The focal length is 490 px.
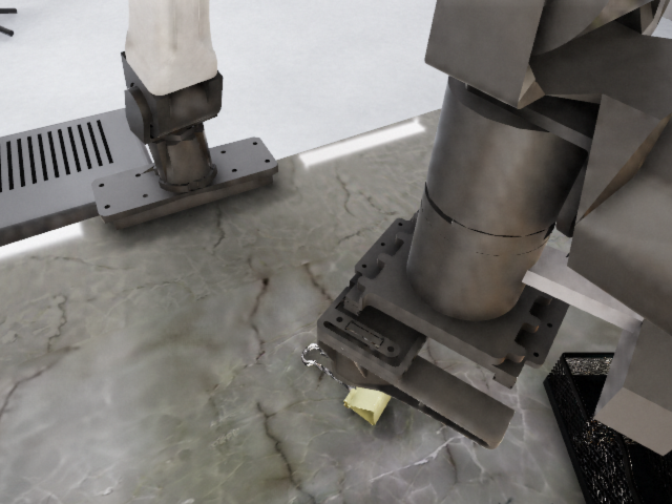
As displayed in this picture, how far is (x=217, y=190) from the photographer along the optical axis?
0.538 meters

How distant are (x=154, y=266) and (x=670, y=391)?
0.421 m

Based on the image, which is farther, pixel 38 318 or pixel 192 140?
pixel 192 140

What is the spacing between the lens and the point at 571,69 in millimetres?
150

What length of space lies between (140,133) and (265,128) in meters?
1.590

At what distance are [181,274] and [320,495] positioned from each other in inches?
9.52

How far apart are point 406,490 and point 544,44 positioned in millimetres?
299

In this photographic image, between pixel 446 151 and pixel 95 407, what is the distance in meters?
0.335

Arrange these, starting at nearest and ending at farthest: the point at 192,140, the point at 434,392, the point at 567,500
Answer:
the point at 434,392, the point at 567,500, the point at 192,140

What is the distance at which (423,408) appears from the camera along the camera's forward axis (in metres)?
0.247

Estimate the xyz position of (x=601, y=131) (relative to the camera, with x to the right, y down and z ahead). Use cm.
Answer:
(7.5, -3.4, 14.2)

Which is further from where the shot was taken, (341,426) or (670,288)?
(341,426)

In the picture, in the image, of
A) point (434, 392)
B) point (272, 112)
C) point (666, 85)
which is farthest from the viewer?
point (272, 112)

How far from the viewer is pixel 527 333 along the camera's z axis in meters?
0.237

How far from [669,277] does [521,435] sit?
0.262 meters

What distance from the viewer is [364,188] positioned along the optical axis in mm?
563

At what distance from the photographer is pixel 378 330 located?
250 millimetres

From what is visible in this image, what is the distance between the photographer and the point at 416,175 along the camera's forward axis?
1.904 feet

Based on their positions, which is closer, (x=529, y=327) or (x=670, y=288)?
(x=670, y=288)

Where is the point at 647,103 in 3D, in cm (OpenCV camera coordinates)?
(8.2, -3.9, 13.3)

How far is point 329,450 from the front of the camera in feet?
1.161

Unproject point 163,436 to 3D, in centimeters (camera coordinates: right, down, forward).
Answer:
(-12.9, 13.7, 35.8)

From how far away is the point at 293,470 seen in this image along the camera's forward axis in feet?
1.127
